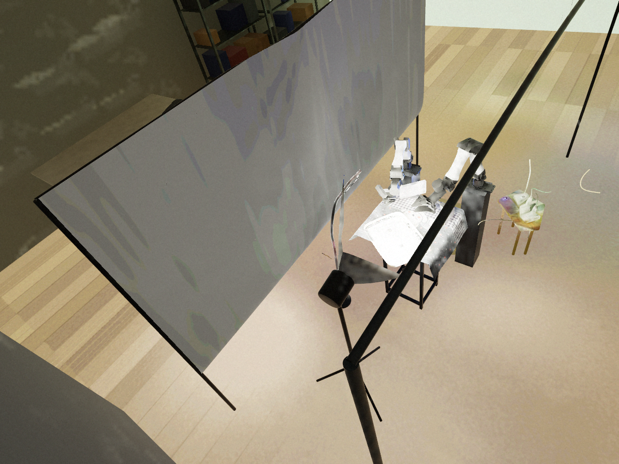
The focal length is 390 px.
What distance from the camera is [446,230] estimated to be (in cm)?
233.6

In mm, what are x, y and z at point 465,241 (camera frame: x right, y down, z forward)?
(1147, 69, 2851)

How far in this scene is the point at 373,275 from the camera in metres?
2.13

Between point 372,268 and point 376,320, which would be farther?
point 372,268

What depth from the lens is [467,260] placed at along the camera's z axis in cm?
298.2

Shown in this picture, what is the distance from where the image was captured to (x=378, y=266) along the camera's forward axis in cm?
228.1

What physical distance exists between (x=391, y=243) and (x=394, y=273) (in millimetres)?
212

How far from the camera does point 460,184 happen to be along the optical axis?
0.70m

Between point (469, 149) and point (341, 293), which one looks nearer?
point (341, 293)

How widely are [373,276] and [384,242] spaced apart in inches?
12.77

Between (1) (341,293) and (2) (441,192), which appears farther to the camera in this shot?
(2) (441,192)

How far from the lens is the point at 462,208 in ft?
8.70

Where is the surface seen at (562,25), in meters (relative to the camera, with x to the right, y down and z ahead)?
(0.683, -0.558, 1.050)

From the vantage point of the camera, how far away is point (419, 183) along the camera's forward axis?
252.4 cm

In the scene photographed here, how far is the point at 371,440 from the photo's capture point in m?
0.74

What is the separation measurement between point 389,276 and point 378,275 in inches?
2.47

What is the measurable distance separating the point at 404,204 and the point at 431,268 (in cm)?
52.0

